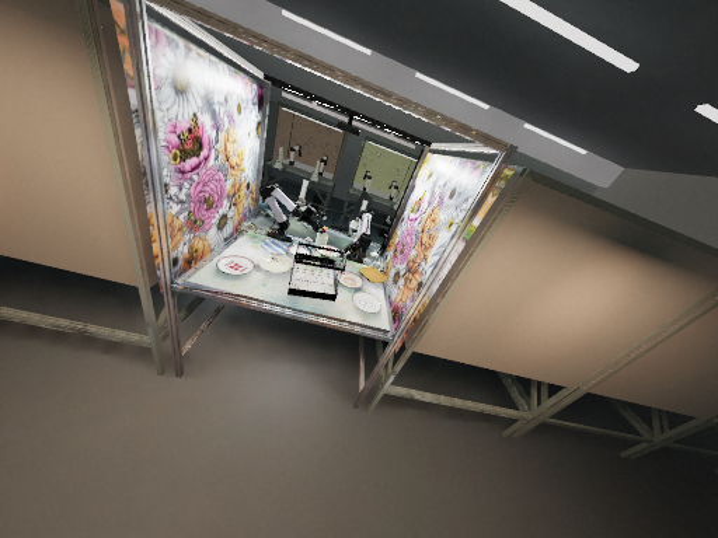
How far into the scene is the cream plate near [272, 261], counting from the camera?
a. 1.4 m b. 2.4 m c. 4.1 m
-> a.
What's the z-distance of the black wire dish rack near [317, 293] from the camera?
a. 0.8 m b. 1.9 m c. 0.5 m d. 1.2 m
-> d.
What's the camera's distance to the white plate near [368, 303]?
a. 1.4 m b. 2.3 m c. 0.9 m d. 0.5 m
-> a.
Depth-wise, which is further back, the point at [227, 289] or the point at [352, 272]?
a. the point at [227, 289] b. the point at [352, 272]
-> b.
